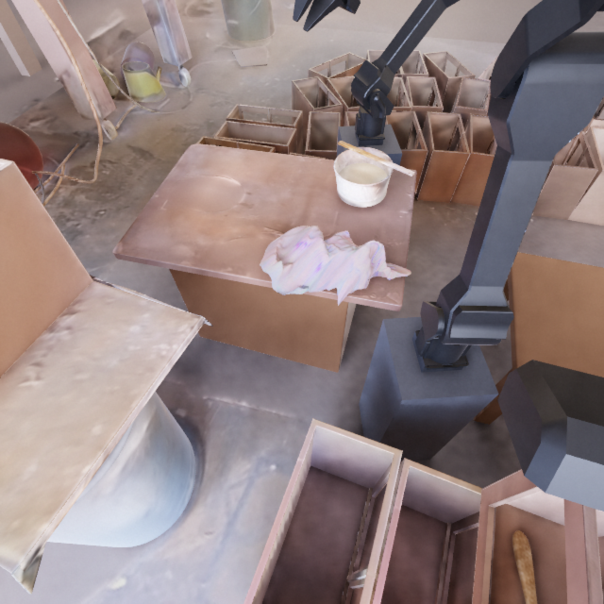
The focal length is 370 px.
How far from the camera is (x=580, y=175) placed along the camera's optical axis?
1165 millimetres

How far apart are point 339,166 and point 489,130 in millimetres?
938

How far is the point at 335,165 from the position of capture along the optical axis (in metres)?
0.752

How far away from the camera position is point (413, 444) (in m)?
0.712

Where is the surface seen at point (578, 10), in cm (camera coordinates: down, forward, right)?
(-18.9, 23.7, 17.9)

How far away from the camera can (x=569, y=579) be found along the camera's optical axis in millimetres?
244

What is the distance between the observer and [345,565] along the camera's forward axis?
1.795 ft

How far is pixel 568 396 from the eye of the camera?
14.2cm

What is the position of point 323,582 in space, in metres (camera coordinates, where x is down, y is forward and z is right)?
(0.410, 0.536, 0.031)

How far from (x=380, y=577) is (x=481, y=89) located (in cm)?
179.4

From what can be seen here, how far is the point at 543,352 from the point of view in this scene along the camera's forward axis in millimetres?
701

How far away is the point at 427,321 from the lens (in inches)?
19.20

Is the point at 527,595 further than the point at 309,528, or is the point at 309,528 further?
the point at 309,528

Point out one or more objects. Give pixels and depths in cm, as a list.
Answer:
- crumpled cloth (293,270): 63.2 cm
- brown box (441,188): 132.1 cm
- white round container (357,187): 71.6 cm
- flat board (112,359): 47.4 cm

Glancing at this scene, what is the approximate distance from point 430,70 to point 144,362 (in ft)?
5.983

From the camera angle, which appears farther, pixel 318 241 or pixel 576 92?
pixel 318 241

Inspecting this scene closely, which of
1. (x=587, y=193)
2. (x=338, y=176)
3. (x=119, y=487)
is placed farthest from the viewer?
(x=587, y=193)
